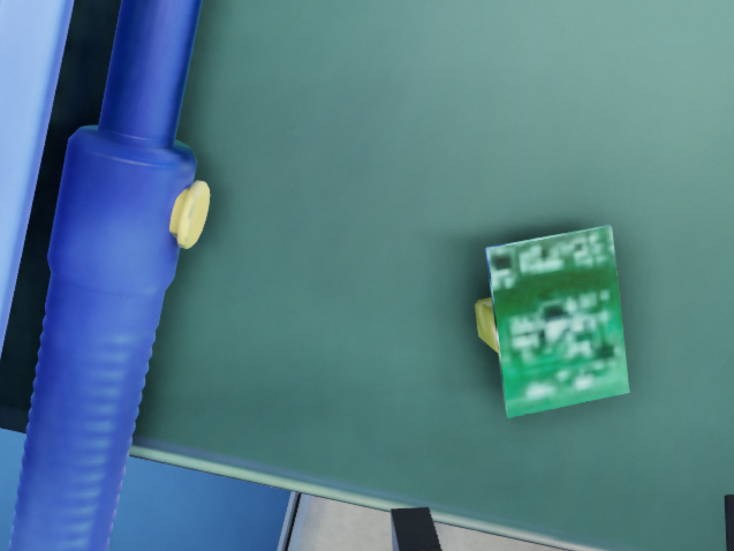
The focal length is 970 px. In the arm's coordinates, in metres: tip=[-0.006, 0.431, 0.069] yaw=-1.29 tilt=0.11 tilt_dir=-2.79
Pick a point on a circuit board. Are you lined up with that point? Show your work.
Circuit board: at (558, 304)
Going straight down, the gripper lands at: (489, 378)
Offset right in the image: about 0.016 m
Offset up in the image: about 0.027 m
Image right, in the arm's axes = (cos(yaw), sin(yaw)) = (cos(-1.29), sin(-1.29)) = (0.277, -0.961)
Image up, in the arm's axes = (-sin(yaw), cos(yaw)) = (0.961, 0.277)
Move = offset right * image right + offset up * image up = 0.016 * (0.277, -0.961) + 0.027 * (0.961, 0.277) = (0.030, -0.008) m
New position = tip + move = (-0.006, 0.431) + (0.030, -0.008) = (0.024, 0.423) m
Distance to move = sqrt(0.030^2 + (-0.008)^2) = 0.031 m
Lined up (within 0.02 m)? 0.031 >= 0.02, so no
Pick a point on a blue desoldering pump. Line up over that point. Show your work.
Blue desoldering pump: at (78, 405)
Going straight down, the gripper lands at: (489, 378)
Offset right in the image: about -0.113 m
Offset up in the image: about 0.011 m, ignoring height (the point only appears below the landing spot because of the viewpoint)
Image right, in the arm's axes = (cos(yaw), sin(yaw)) = (cos(-1.29), sin(-1.29)) = (0.277, -0.961)
Image up, in the arm's axes = (-sin(yaw), cos(yaw)) = (0.961, 0.277)
Move = offset right * image right + offset up * image up = -0.113 * (0.277, -0.961) + 0.011 * (0.961, 0.277) = (-0.021, 0.112) m
New position = tip + move = (-0.006, 0.431) + (-0.021, 0.112) = (-0.027, 0.543) m
Distance to move = sqrt((-0.021)^2 + 0.112^2) = 0.114 m
Lined up to begin with (within 0.02 m)? 0.114 >= 0.02, so no
